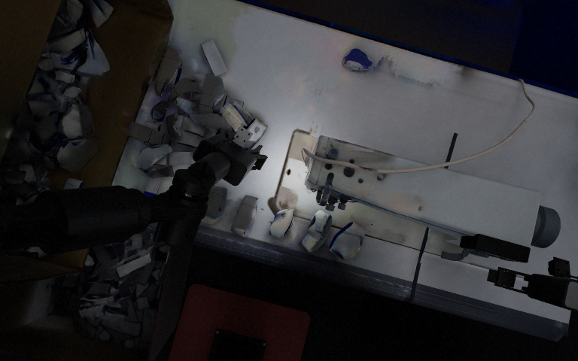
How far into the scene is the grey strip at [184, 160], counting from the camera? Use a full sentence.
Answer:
Seen from the camera, the grey strip at [184, 160] lies at a depth of 1038 millimetres.
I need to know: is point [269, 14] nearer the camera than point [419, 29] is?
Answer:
yep
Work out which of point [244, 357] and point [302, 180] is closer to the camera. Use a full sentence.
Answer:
Point [244, 357] and point [302, 180] differ in depth, and the closer of them is point [302, 180].
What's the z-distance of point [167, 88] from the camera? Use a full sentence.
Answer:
The range from the camera to point [167, 88] is 1059 millimetres.
